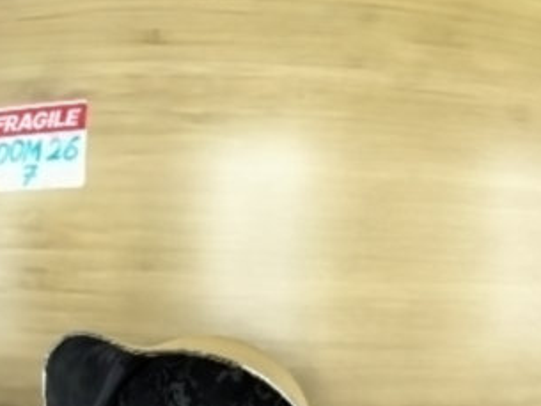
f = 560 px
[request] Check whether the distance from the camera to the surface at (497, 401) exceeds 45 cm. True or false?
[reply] False
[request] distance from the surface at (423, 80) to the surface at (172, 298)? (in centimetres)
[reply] 13.4 cm
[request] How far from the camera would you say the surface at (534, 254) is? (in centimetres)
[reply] 20.9 cm
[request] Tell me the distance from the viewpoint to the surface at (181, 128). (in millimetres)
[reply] 217 mm
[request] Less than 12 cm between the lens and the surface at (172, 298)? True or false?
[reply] False
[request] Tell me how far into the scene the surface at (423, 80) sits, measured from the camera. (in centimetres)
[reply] 22.5 cm
